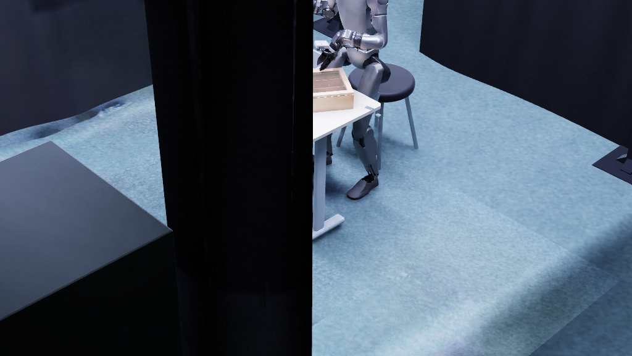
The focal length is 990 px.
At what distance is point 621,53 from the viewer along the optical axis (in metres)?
5.14

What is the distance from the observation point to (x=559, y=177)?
5092 mm

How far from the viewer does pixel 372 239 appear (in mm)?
4642

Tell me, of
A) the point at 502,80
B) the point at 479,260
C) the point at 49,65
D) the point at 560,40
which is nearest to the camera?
the point at 479,260

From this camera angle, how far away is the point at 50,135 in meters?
5.33

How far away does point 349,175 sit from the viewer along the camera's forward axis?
5.07 metres

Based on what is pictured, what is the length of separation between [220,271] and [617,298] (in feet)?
6.94

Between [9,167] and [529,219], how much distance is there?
272.6 cm

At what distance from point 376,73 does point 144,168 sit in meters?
1.34

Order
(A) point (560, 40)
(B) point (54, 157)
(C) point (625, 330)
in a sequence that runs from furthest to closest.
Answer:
(A) point (560, 40), (C) point (625, 330), (B) point (54, 157)

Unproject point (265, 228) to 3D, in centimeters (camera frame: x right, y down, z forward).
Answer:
(-14.7, 14.7, 286.8)

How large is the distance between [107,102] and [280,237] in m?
2.99

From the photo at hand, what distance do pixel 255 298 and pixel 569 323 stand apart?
1744mm

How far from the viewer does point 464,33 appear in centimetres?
582.2

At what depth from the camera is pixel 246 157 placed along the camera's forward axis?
2739 mm

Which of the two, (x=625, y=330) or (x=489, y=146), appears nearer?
(x=625, y=330)

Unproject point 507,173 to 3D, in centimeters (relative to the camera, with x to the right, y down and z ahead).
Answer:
(98.8, -2.1, 510.6)

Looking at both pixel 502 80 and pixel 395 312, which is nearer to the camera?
pixel 395 312

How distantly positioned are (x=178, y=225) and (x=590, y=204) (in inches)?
102.70

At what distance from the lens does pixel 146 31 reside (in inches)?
209.94

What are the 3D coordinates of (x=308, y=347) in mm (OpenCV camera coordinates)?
(-25, 547, 3196)

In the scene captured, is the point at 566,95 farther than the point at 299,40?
Yes

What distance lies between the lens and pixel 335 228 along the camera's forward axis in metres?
4.71
